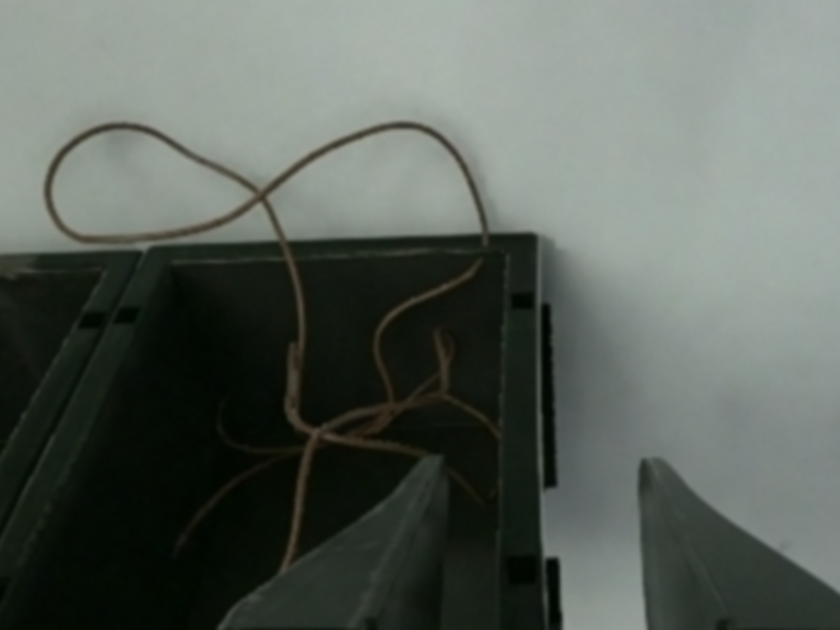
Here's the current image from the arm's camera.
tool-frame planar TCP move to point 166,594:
Left: 10.8 cm, down: 4.0 cm
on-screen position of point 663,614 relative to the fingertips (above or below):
Below
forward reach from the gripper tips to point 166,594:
3.5 cm
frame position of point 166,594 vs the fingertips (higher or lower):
Lower
